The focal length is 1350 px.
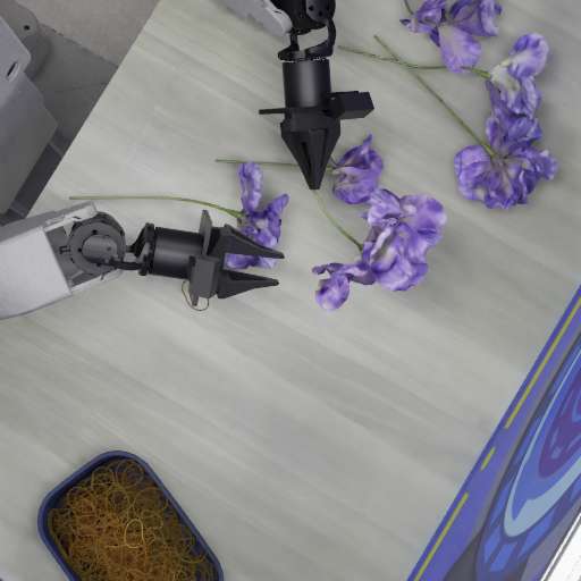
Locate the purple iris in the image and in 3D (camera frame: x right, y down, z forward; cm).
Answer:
(406, 264), at (13.0, -2.9, 152.0)

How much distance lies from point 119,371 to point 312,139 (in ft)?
1.48

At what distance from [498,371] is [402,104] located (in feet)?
1.27

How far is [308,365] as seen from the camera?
182.8 centimetres

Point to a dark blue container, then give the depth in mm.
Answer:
[61,488], 1752 mm

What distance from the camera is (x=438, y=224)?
1562 millimetres

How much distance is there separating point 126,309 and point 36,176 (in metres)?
0.42

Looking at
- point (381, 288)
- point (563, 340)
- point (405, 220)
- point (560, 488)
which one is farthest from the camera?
point (381, 288)

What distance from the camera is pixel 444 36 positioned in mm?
1800

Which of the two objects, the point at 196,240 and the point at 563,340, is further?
the point at 563,340

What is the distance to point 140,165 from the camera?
6.093 feet

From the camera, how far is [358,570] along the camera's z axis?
180.1 centimetres

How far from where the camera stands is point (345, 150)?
1.85m

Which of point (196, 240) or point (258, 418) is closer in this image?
point (196, 240)

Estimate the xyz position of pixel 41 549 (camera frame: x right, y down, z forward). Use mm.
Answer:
(-333, 346, 1810)

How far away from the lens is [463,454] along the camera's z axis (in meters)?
1.81

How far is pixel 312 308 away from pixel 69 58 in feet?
2.67

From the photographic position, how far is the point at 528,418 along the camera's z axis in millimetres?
1639

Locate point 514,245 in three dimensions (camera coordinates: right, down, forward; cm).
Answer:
(30.4, -6.1, 183.9)
